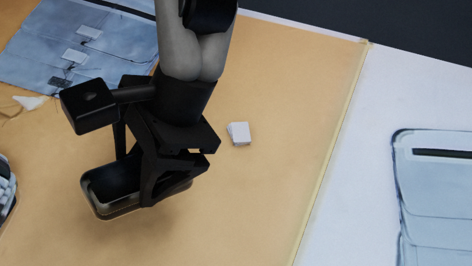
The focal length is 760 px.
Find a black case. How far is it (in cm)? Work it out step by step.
Pixel: (98, 187)
Opposite edges: (109, 163), (127, 213)
Size in the image = √((127 − 109)² + (213 − 163)²) = 53 px
Actual size ≈ 5.6 cm
Depth = focal length × actual size / size in the image = 760 × 5.6 / 53 = 80.3 cm
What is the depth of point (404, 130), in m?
0.901
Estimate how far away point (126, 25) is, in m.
1.024
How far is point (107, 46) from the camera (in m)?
0.996
